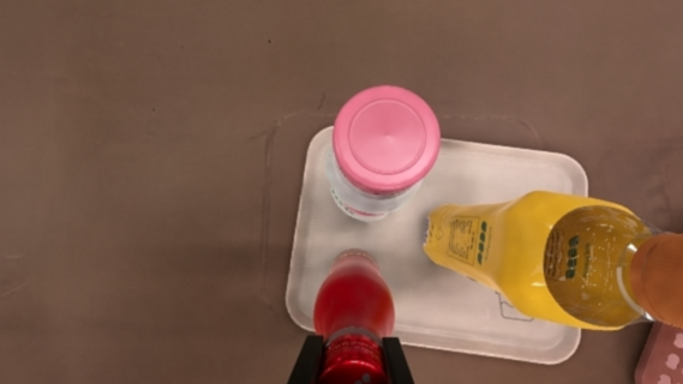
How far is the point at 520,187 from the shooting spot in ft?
0.908

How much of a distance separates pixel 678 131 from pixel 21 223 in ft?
2.475

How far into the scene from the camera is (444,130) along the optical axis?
0.291 metres

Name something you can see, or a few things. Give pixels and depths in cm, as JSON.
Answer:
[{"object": "red soda bottle", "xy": [372, 309], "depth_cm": 12.6}, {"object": "yellow drink bottle", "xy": [499, 245], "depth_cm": 12.9}]

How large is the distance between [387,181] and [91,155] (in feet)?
1.235

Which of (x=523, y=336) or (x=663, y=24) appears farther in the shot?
(x=663, y=24)

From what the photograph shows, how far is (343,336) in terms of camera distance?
0.319ft

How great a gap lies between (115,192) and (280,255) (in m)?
0.201

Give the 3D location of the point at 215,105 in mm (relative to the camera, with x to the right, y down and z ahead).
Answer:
(-145, -101, 311)

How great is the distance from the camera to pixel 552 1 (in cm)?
29.8

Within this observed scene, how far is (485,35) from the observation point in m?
0.299

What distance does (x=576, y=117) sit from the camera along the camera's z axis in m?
0.283

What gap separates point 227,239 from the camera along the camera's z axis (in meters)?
0.294

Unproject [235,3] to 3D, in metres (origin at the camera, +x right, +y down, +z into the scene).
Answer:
(-0.126, -0.229, 0.322)

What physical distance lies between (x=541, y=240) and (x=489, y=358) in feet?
0.765

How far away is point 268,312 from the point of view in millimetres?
284
